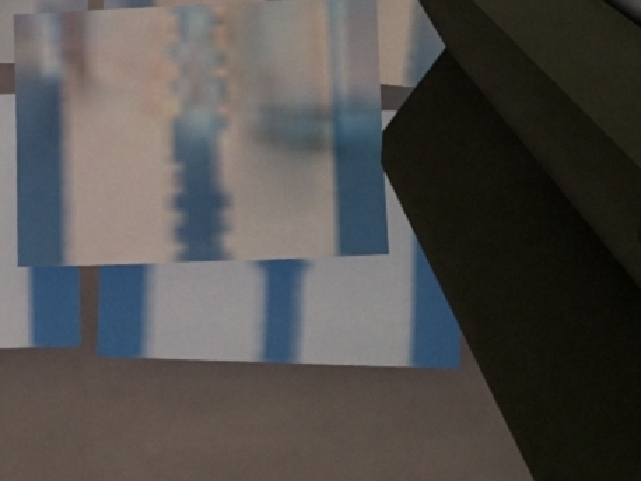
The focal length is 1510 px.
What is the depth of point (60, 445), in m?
0.133
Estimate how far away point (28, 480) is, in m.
0.132
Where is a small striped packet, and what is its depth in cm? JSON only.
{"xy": [160, 141], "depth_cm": 12.5}
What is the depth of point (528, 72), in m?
0.075
